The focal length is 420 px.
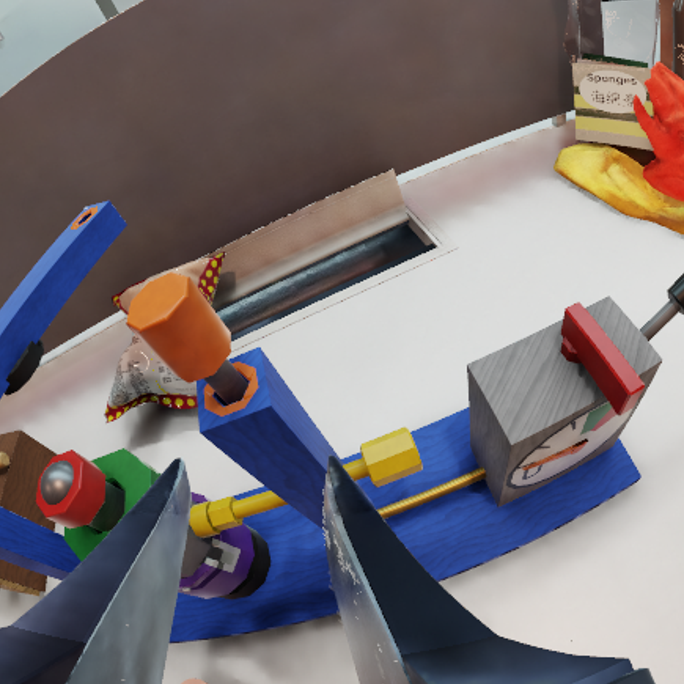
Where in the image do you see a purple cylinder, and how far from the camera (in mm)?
(227,576), 224 mm

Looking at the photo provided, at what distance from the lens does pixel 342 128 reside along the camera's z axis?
451mm

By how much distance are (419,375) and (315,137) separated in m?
0.293

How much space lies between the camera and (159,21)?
11.77 inches

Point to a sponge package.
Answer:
(604, 60)

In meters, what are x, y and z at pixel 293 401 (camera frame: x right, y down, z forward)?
(-0.019, 0.023, 0.163)

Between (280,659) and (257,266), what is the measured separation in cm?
41.5

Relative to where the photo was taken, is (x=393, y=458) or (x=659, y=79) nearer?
(x=393, y=458)

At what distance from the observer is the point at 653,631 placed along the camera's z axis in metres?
0.181

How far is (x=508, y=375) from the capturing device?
20.0 cm

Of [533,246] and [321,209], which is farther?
[321,209]

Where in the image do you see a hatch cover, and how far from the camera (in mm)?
(308, 233), 494 mm

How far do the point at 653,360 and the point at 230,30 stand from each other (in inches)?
17.41

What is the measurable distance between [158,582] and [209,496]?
0.960 ft

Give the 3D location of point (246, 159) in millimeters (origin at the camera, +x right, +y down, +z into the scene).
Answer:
(-105, -207, 441)

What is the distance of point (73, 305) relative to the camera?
1.599 ft

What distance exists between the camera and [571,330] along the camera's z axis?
0.605ft

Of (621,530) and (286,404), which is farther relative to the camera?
(621,530)

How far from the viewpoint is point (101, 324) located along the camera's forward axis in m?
0.555

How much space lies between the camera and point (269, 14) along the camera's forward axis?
0.332m
